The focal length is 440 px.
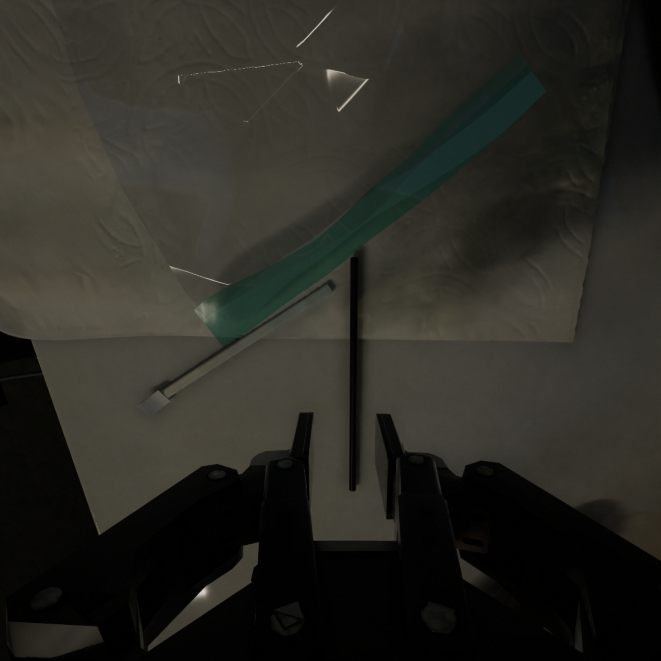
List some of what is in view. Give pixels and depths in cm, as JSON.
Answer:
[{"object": "black stirrer straw", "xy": [351, 482], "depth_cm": 22.3}]

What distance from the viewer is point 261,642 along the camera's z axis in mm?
70

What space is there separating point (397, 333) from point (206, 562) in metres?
0.127

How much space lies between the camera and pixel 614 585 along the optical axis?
3.31 inches

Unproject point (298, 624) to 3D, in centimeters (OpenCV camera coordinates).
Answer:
(-0.5, 4.8, 7.2)

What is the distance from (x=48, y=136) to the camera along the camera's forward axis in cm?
19.0

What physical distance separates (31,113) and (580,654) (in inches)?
10.11

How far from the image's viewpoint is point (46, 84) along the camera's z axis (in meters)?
0.187

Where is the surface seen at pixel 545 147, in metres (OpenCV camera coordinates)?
(0.093, -0.080, 0.189)

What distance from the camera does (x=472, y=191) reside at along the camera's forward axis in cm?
19.4

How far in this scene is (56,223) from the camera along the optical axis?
0.656 feet

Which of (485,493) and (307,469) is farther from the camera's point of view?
(307,469)

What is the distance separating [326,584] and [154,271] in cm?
16.1

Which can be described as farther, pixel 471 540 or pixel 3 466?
pixel 3 466

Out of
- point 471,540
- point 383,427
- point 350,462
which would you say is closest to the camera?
point 471,540

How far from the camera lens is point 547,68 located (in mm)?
183

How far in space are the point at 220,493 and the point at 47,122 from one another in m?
0.179

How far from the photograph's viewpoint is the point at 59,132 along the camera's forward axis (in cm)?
19.0
